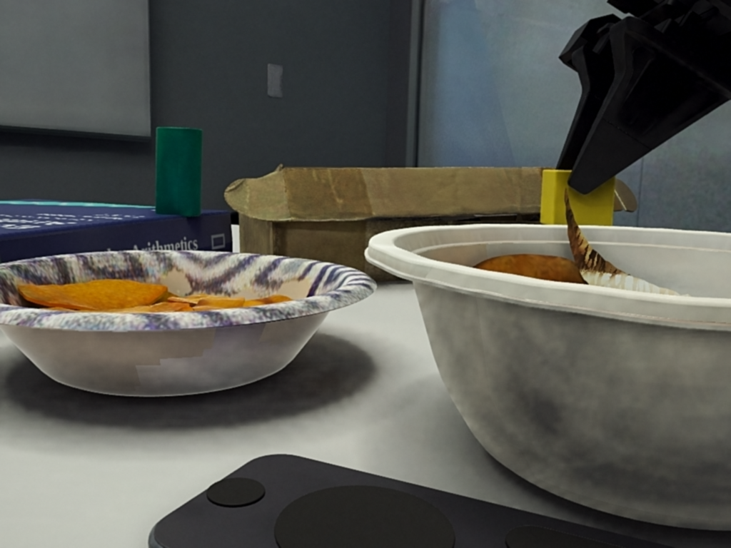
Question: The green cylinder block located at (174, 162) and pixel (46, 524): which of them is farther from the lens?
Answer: green cylinder block located at (174, 162)

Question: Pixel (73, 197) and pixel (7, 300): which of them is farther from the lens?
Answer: pixel (73, 197)

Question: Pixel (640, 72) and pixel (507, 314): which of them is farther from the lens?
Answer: pixel (640, 72)

